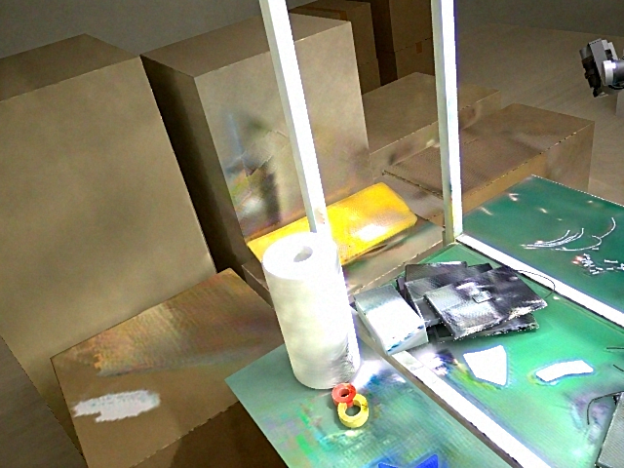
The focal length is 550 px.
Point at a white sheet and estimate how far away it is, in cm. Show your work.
Pixel: (494, 372)
Opposite edges: (473, 371), (505, 364)
Size in the image = √((505 - 473)² + (371 - 364)²) = 33 px
True size ≈ 7.2 cm
Distance = focal length · true size / size in the image = 550 · 7.2 / 33 = 120.0 cm
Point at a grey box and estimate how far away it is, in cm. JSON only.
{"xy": [400, 323], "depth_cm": 127.4}
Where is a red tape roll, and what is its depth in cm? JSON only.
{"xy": [347, 388], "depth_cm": 120.9}
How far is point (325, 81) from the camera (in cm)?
194.2
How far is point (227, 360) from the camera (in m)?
1.596
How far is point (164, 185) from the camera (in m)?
1.904
